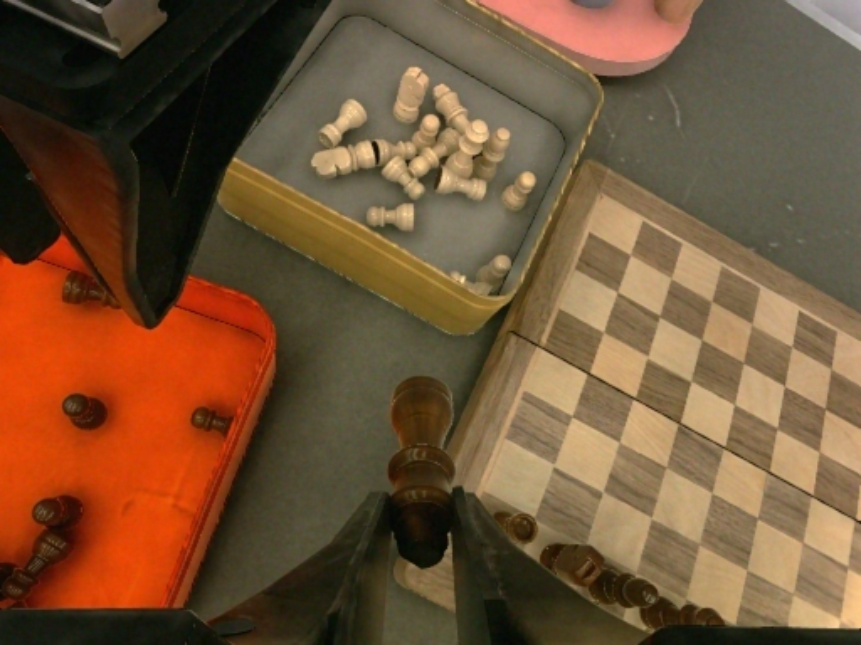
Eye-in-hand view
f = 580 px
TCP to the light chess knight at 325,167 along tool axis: 25.0 cm
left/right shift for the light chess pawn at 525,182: 6.2 cm to the right
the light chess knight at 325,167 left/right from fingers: 6.1 cm to the left
